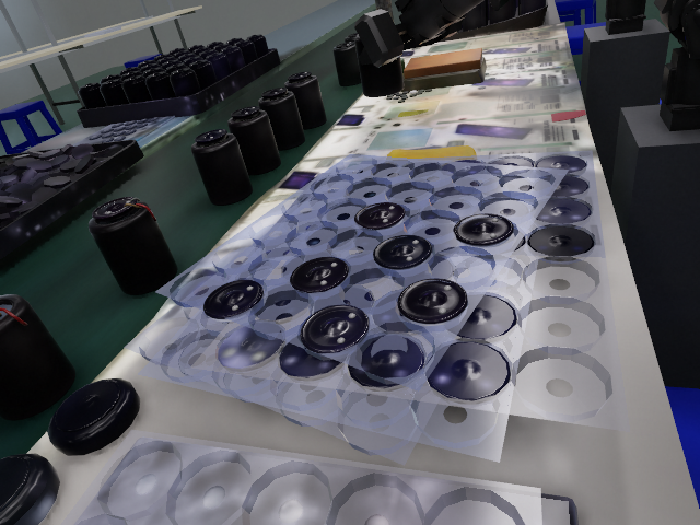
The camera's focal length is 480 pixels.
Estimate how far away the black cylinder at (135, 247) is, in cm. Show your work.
Actual size ≈ 6.2 cm
Endpoints: (107, 262), (162, 234)
Apparent size = √((162 − 107)² + (262 − 234)²) = 62 px
Depth = focal length × actual size ÷ apparent size = 480 × 6.2 ÷ 62 = 48.0 cm
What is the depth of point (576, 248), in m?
0.34
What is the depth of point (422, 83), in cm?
90.5
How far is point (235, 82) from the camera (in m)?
1.22
